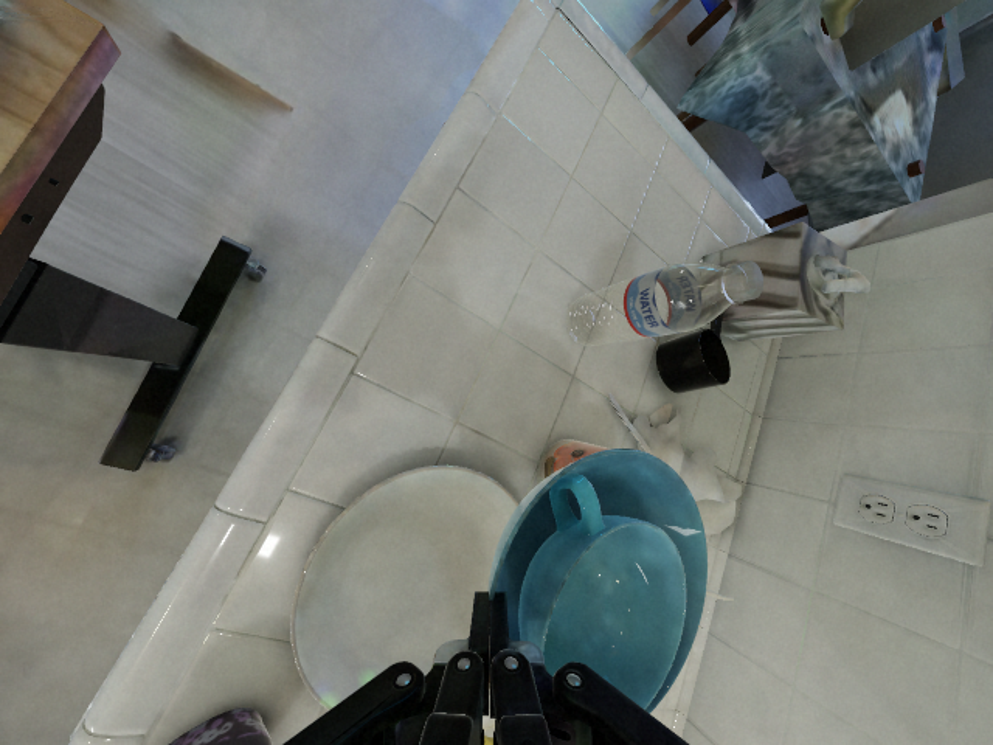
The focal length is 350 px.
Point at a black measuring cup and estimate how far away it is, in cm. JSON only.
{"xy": [678, 357], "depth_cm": 44.2}
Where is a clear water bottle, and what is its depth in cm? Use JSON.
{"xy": [694, 295], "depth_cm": 28.2}
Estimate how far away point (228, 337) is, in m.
1.03
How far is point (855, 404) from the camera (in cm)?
48.5
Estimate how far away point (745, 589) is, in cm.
48.9
